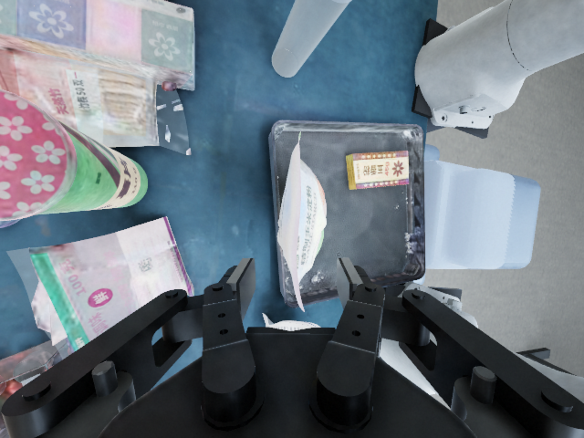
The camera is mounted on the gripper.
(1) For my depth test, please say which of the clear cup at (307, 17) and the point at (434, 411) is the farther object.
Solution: clear cup at (307, 17)
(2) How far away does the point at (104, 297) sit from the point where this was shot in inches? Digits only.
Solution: 9.4
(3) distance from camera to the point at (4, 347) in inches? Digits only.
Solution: 11.5
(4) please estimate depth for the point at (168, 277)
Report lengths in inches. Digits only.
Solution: 12.2
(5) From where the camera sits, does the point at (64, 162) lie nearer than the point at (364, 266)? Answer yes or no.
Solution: yes
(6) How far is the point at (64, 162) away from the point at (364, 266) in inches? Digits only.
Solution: 16.6
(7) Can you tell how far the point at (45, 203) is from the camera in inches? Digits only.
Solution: 5.3
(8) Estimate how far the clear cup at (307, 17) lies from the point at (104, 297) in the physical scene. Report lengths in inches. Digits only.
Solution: 13.8
